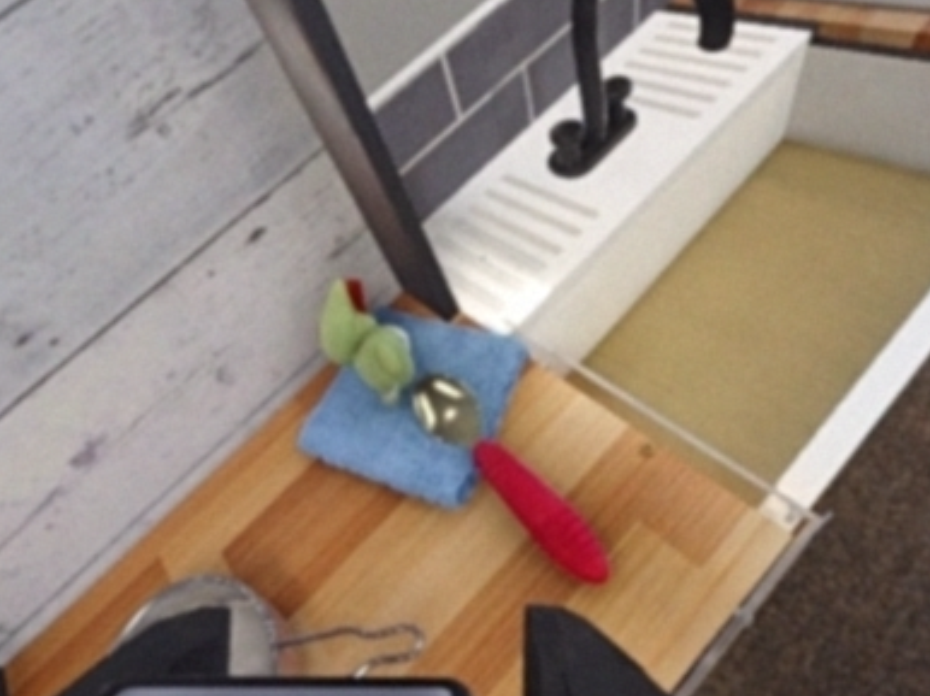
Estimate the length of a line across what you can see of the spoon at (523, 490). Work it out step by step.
True span ≈ 13.2 cm
Edges: (419, 380), (608, 580)
Span in the image = √((608 − 419)² + (580 − 380)²) = 275 px
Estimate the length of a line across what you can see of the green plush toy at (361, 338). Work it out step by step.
True span ≈ 6.5 cm
Edges: (327, 298), (404, 389)
Span in the image = √((404 − 327)² + (389 − 298)²) = 119 px
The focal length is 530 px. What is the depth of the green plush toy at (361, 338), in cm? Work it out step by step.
Depth = focal length × true span / span in the image = 530 × 6.5 / 119 = 28.9 cm
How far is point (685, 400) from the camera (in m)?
0.36
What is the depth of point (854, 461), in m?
0.68
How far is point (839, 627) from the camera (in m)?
0.59
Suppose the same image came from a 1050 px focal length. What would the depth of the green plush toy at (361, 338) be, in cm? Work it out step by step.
Depth = focal length × true span / span in the image = 1050 × 6.5 / 119 = 57.4 cm
